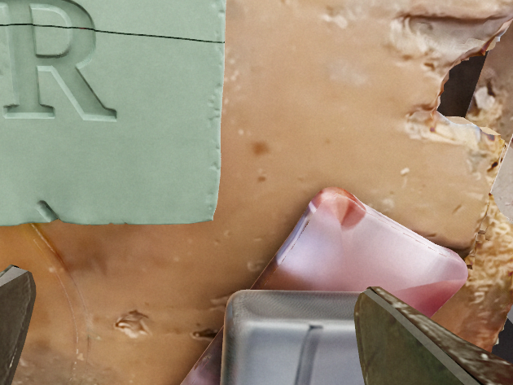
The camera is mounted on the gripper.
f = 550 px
To be level with pixel (424, 258), the gripper must still advance 6.8 cm.
Aligning the TCP with pixel (480, 1) requires a shift to the right.
The side of the gripper that pixel (424, 258) is on is the right.
The Euclidean distance from the gripper fingertips to pixel (177, 340) is 14.3 cm.
In the pointing direction, the distance still to close between the jaws and pixel (480, 1) is 12.2 cm.
